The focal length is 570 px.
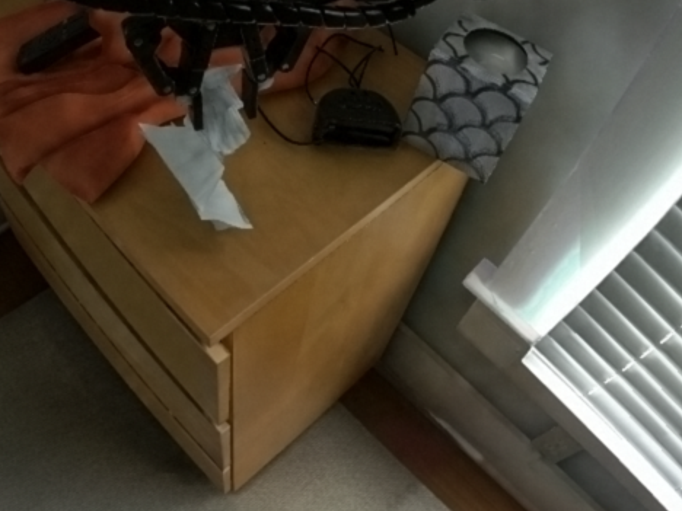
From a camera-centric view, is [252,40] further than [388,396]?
No

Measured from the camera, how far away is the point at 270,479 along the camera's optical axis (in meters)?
1.12

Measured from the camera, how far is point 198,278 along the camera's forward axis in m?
0.50

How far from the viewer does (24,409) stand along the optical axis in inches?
42.00

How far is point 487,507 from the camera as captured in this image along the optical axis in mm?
1183

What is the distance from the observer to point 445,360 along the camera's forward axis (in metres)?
1.17

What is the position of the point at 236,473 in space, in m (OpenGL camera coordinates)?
(-0.183, -0.398, -0.964)

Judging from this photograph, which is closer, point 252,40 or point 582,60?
point 252,40

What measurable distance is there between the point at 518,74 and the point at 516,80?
1.2 centimetres

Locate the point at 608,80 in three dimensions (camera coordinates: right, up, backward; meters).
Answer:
(0.320, 0.203, -0.599)

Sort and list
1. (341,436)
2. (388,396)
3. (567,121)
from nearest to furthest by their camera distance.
(567,121) → (341,436) → (388,396)

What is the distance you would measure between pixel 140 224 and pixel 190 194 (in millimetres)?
89

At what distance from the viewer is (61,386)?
1.12 m

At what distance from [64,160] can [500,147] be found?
0.46 m

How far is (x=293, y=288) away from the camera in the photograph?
1.791 feet

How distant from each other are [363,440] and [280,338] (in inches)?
26.96

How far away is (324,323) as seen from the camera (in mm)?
719
